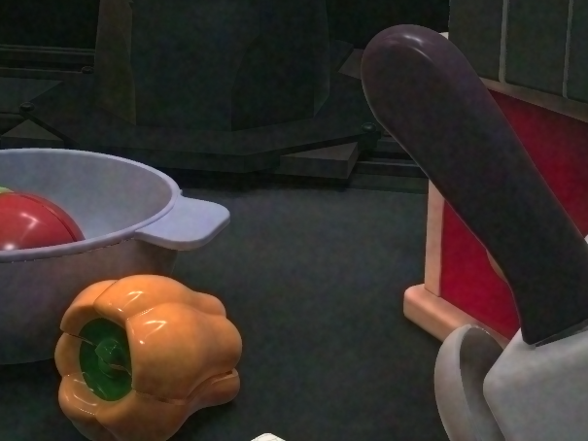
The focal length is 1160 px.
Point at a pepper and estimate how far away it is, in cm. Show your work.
Pixel: (168, 322)
Opposite edges: (99, 281), (213, 375)
Apparent size = √((213 - 99)² + (375 - 281)²) = 148 px
Actual size ≈ 4.5 cm
Distance = focal length · actual size / apparent size = 1160 · 4.5 / 148 = 35.3 cm
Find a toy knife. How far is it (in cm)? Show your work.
Pixel: (492, 195)
Opposite edges: (449, 204), (527, 153)
Apparent size = √((527 - 449)² + (204 - 153)²) = 93 px
Actual size ≈ 1.5 cm
Distance = focal length · actual size / apparent size = 1160 · 1.5 / 93 = 18.7 cm
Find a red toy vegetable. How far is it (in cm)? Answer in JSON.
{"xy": [52, 207], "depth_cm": 39.3}
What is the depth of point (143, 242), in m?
0.39
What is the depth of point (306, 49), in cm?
62.0
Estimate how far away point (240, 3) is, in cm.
59.4
